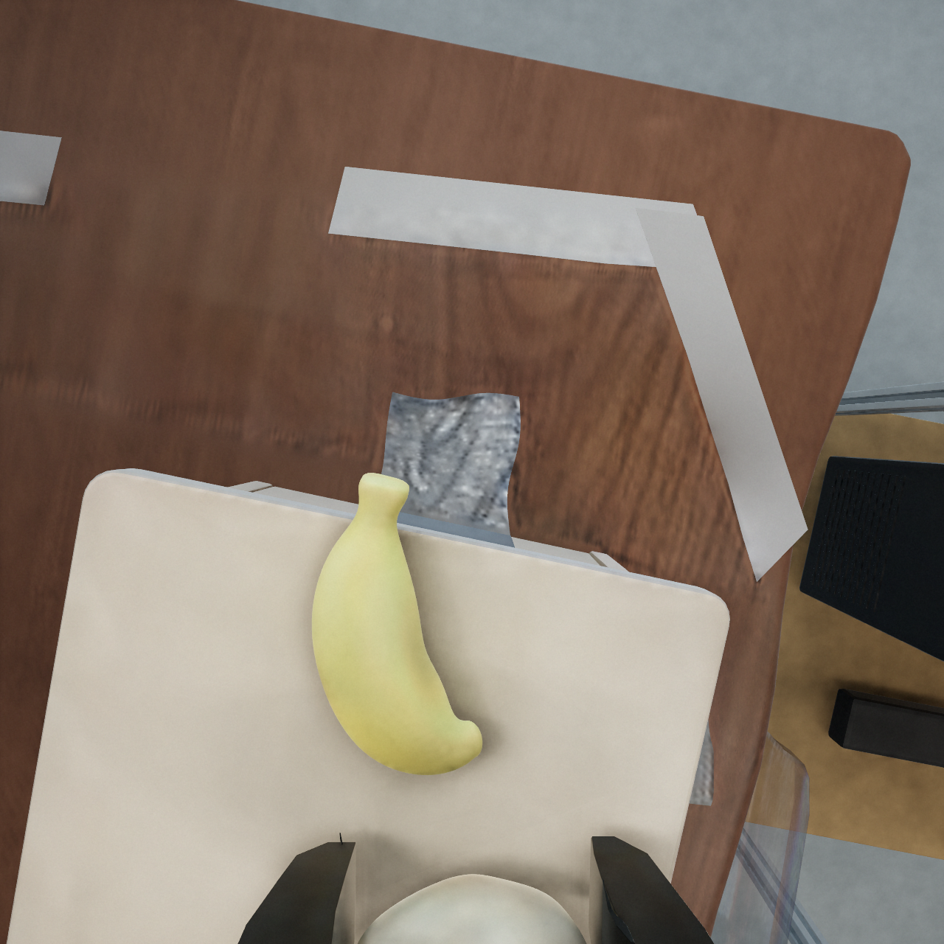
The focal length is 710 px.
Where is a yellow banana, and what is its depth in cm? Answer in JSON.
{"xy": [378, 667], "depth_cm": 14.1}
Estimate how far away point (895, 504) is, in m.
0.660
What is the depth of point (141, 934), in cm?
16.8
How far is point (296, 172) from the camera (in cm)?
25.7
